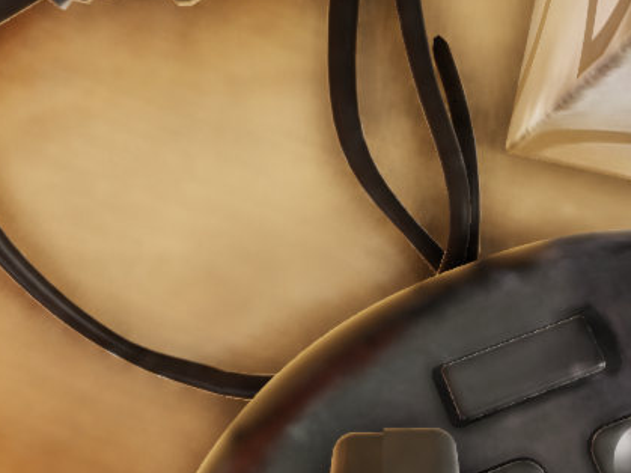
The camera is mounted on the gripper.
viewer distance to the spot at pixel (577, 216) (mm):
157
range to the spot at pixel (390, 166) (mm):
157
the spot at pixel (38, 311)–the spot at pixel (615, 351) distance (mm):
74
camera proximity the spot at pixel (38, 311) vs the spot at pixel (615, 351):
spot at pixel (615, 351)
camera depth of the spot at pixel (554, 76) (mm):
131
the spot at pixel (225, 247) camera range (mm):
155
